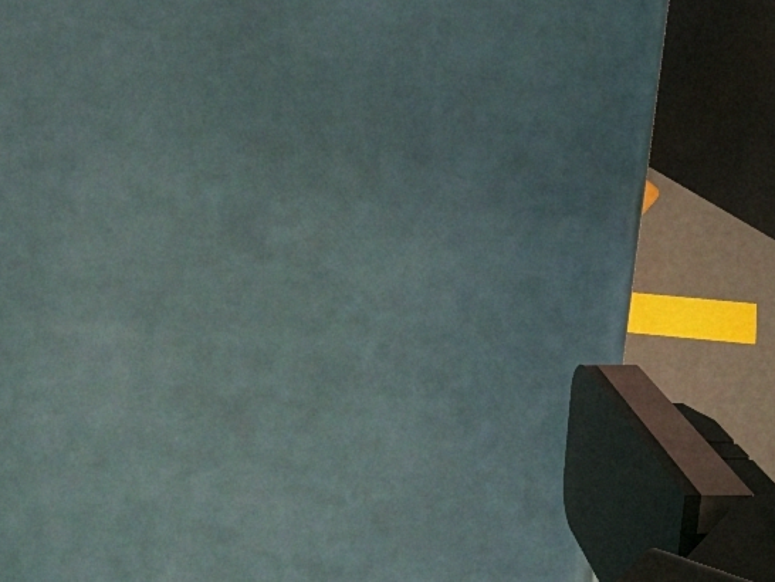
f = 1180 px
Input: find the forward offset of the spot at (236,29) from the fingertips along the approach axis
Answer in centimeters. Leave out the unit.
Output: 30
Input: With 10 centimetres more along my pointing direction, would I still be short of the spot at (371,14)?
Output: yes
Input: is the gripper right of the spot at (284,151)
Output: no
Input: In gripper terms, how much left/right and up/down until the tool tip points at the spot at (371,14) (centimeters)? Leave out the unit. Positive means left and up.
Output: (-5, 3)
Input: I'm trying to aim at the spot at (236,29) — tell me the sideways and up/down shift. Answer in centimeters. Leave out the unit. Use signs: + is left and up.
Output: (0, 2)
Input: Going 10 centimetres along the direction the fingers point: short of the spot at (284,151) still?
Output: yes
